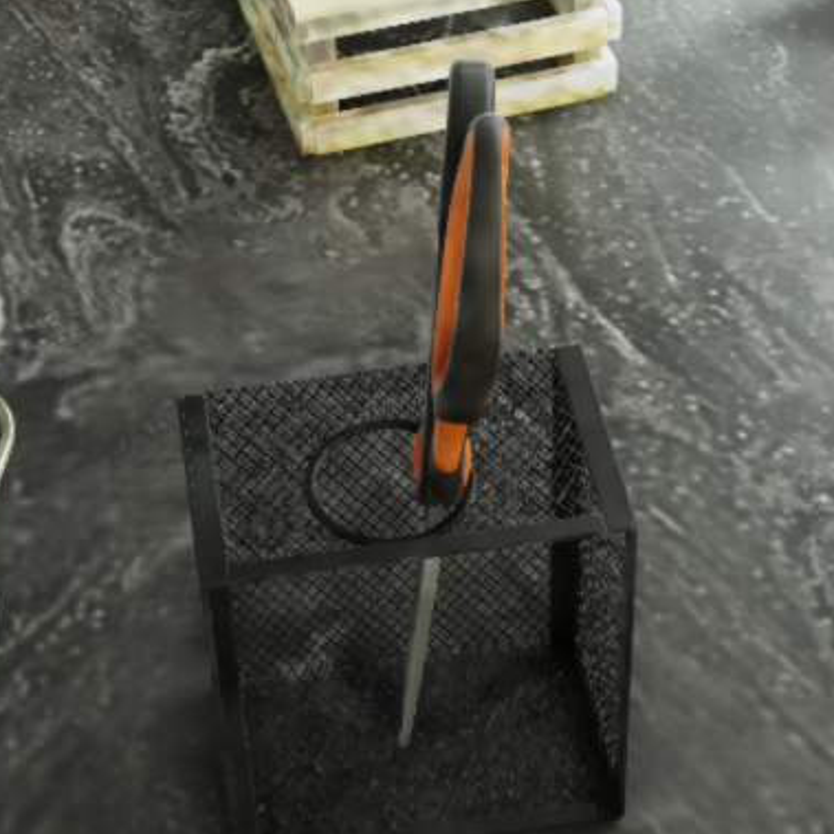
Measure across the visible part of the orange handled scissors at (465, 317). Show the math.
Physical size ≈ 10.0 cm
Opposite edges: (447, 508), (489, 64)
Size in pixels = √((489 - 447)² + (508 - 64)²) = 446 px
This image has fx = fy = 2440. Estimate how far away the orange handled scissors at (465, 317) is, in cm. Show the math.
Distance from the camera = focal length × physical size / size in pixels = 2440 × 10.0 / 446 = 54.7 cm
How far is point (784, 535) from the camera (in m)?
0.668
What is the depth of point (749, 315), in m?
0.734
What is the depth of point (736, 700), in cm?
62.7
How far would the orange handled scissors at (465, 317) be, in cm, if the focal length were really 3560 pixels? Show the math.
Distance from the camera = focal length × physical size / size in pixels = 3560 × 10.0 / 446 = 79.8 cm
